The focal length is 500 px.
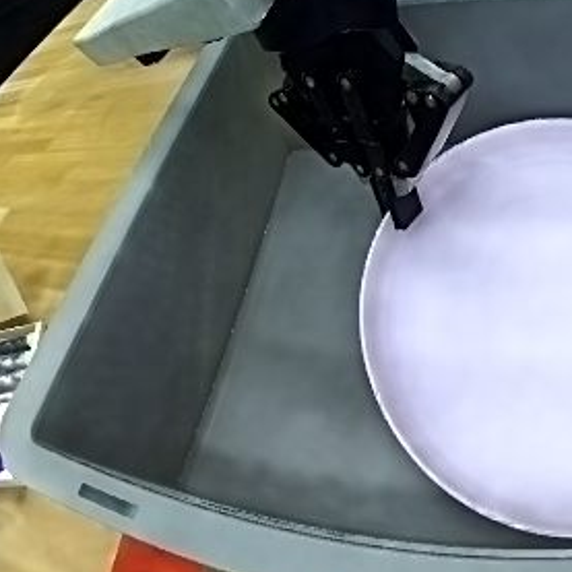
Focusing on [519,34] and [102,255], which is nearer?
[102,255]

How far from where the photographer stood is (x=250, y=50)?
295 mm

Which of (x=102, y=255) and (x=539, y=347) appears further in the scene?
(x=539, y=347)

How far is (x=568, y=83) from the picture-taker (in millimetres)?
262

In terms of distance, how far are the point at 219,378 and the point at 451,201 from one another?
0.17m

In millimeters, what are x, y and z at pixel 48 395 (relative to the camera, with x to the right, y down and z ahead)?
(-84, 44, 165)

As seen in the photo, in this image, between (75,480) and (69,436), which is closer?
(75,480)

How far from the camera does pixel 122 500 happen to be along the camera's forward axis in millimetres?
136

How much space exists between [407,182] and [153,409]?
0.564 ft

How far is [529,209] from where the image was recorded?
0.28 metres

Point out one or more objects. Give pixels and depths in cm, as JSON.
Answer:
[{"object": "light purple plate", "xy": [513, 374], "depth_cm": 23.4}]

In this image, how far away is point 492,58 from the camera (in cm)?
26.3

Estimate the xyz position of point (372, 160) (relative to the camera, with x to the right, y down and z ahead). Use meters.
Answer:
(0.046, -0.064, 0.251)

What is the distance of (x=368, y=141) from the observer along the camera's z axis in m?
0.24

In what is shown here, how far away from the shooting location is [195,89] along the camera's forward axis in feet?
0.81

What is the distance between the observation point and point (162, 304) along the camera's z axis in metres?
0.23

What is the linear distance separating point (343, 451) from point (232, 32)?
202 mm

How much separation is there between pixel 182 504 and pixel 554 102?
30.4cm
